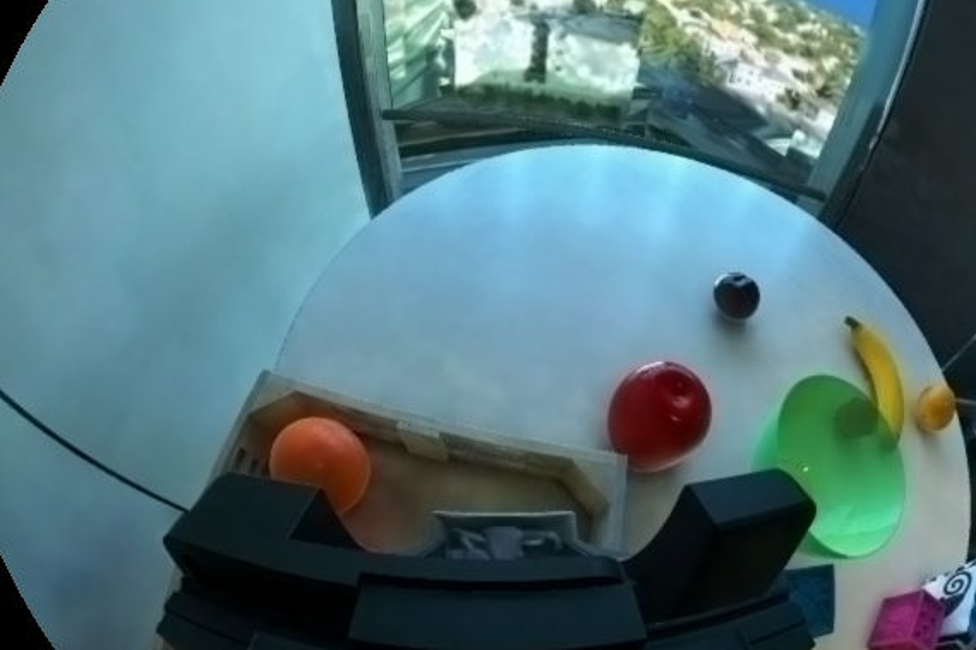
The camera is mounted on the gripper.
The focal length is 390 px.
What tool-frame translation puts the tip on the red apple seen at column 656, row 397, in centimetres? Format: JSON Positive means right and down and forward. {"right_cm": 10.3, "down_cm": -0.6, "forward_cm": 10.8}
